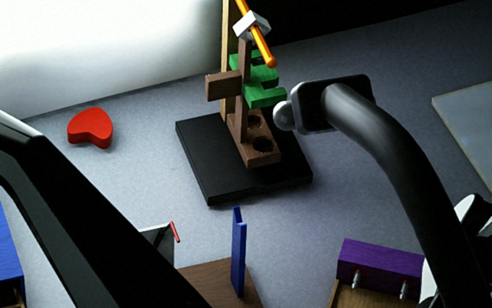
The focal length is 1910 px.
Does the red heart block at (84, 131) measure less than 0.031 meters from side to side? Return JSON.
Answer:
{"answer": false}
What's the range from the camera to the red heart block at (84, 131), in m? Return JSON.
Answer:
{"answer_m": 2.28}
